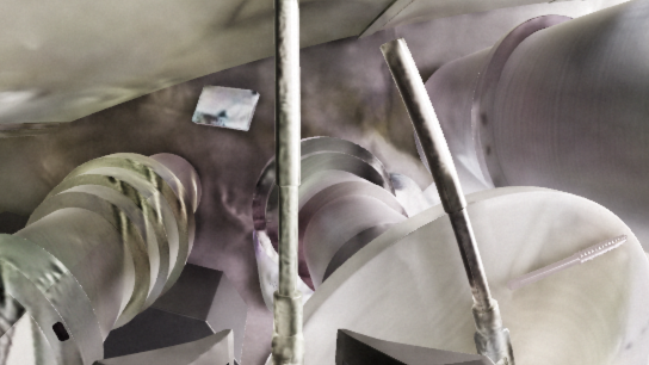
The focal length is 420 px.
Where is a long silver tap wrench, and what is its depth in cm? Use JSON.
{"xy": [284, 345], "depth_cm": 14.2}
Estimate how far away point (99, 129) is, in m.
0.765
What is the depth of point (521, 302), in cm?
15.1
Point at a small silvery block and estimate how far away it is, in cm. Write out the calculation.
Pixel: (232, 105)
Edge pixels: (198, 103), (253, 111)
Apparent size = √((253 - 198)² + (111 - 103)²) = 56 px
True size ≈ 10.1 cm
Depth = focal length · true size / apparent size = 420 · 10.1 / 56 = 75.8 cm
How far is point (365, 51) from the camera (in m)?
0.741
